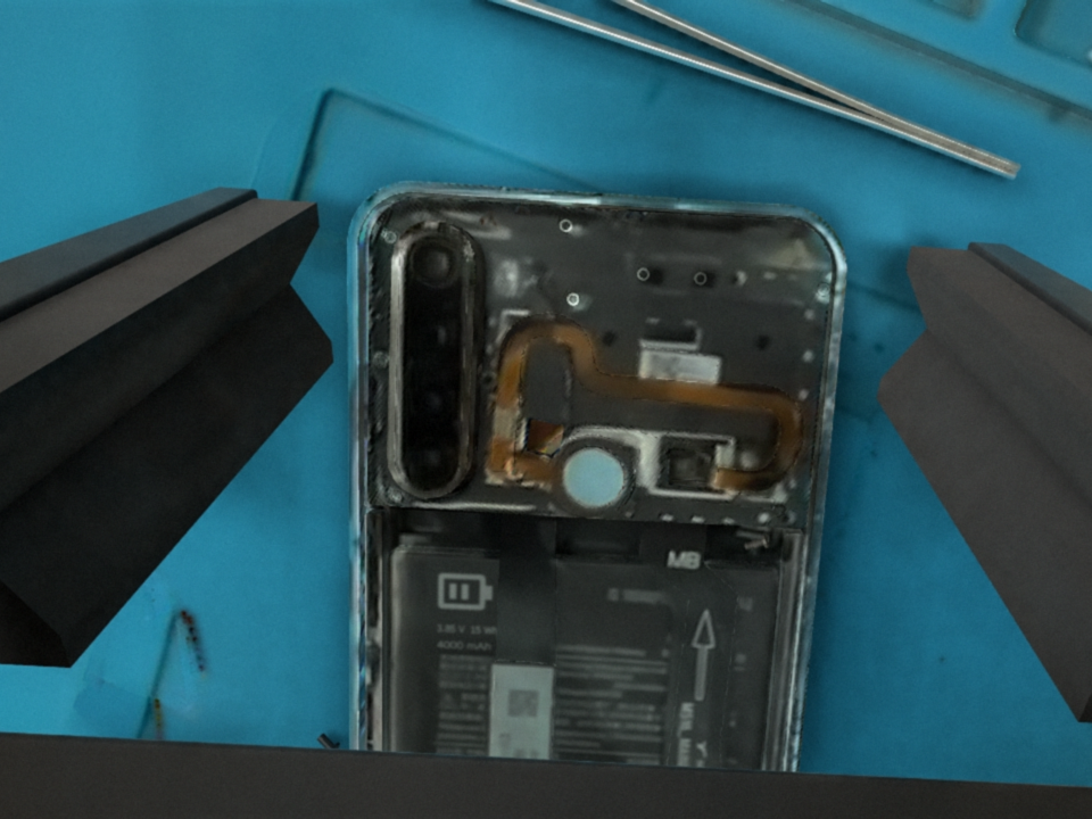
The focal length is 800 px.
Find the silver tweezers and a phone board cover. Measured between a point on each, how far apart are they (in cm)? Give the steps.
Silver tweezers: at (612, 33), depth ≈ 11.1 cm
Phone board cover: at (603, 367), depth ≈ 12.1 cm
Difference across the image ≈ 4.6 cm
Depth difference = 12.1 - 11.1 = 1.0 cm
Distance = sqrt(difference across the image^2 + depth difference^2) = sqrt(4.6^2 + 1.0^2) = 4.7 cm
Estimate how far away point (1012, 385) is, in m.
0.074
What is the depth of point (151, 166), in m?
0.122
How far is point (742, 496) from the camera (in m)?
0.125
